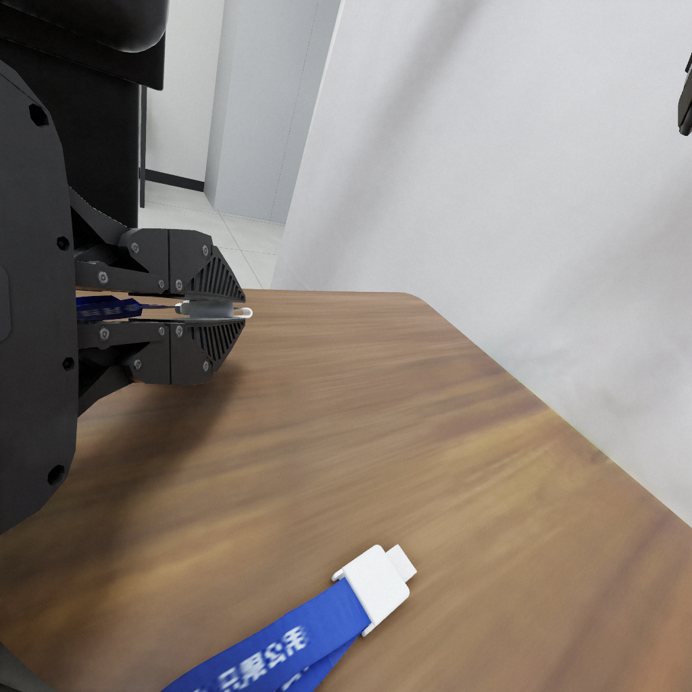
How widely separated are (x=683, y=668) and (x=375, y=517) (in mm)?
179

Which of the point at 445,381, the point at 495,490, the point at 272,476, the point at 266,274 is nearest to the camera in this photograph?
the point at 272,476

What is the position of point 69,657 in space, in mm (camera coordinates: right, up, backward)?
(-92, -103, -114)

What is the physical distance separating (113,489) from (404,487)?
15.6 centimetres

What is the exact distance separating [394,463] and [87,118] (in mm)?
528

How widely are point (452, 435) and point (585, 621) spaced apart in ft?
0.41

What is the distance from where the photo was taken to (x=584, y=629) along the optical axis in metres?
0.18

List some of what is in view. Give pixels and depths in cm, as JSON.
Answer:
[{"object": "blue lanyard", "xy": [130, 309], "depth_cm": 18.2}, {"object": "white clip", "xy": [385, 589], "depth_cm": 15.4}]

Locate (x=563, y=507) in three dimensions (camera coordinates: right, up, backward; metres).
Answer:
(0.157, -0.116, -0.247)

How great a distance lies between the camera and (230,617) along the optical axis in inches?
5.37

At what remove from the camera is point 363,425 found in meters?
0.25

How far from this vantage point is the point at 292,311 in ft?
1.12

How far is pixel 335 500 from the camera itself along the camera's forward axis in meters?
0.19

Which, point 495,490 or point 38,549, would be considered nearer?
point 38,549

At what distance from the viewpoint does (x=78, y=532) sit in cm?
14.1

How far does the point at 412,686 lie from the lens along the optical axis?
0.454 ft

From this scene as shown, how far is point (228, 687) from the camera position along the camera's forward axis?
118 mm

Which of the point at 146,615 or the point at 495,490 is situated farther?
the point at 495,490
